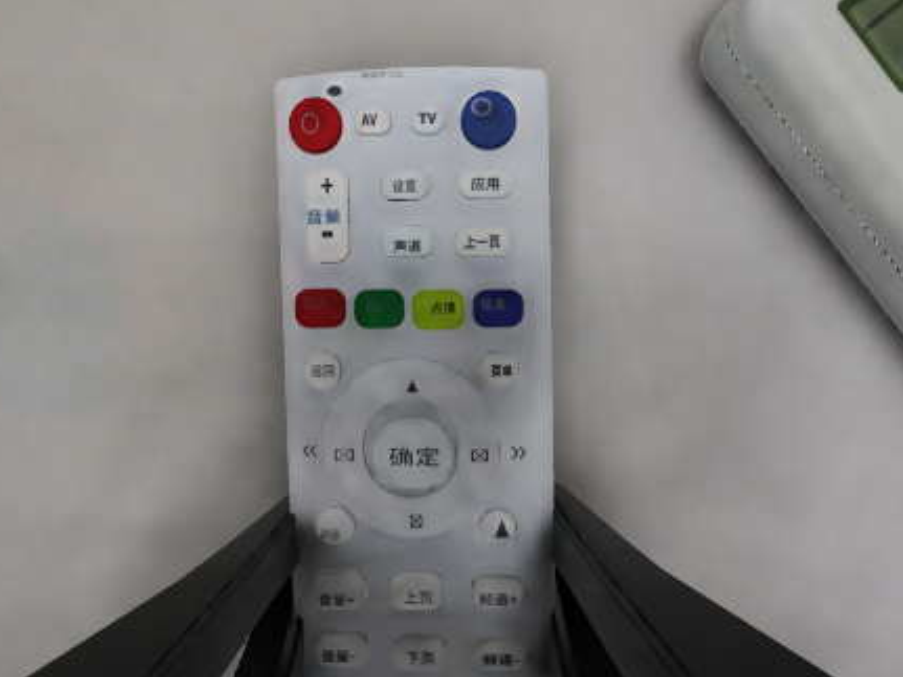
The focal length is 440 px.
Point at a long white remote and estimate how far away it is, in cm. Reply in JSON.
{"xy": [380, 499], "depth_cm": 7.8}
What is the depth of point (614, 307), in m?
0.100
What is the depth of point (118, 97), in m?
0.100
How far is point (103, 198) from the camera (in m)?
0.102
